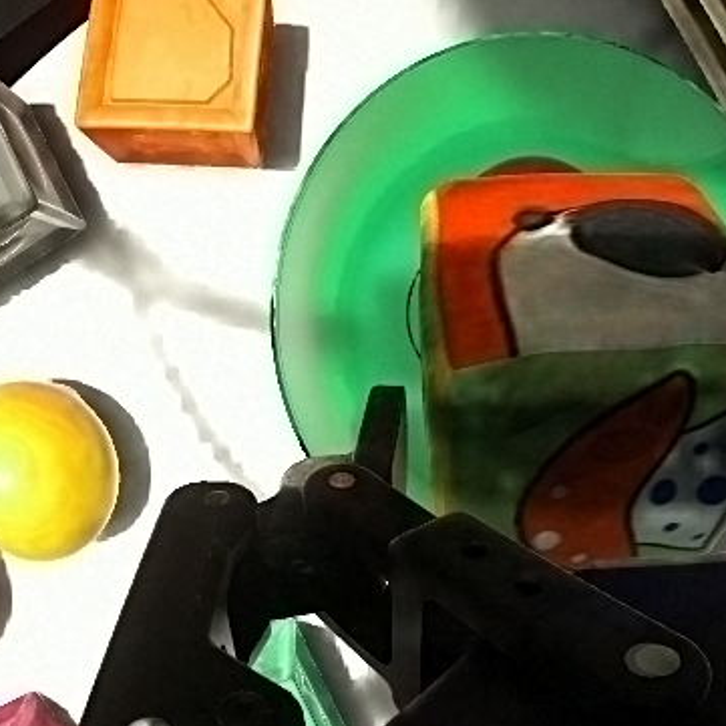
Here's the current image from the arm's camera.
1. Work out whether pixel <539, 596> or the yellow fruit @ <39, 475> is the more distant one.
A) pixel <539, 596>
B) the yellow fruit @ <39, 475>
B)
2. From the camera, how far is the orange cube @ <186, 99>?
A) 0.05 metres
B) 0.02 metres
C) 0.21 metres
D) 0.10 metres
C)
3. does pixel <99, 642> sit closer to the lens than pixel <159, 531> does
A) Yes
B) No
B)
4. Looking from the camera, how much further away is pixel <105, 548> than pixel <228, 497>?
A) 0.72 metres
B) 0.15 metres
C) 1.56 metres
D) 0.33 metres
B)
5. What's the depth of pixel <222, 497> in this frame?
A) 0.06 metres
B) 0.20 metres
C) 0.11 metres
C)
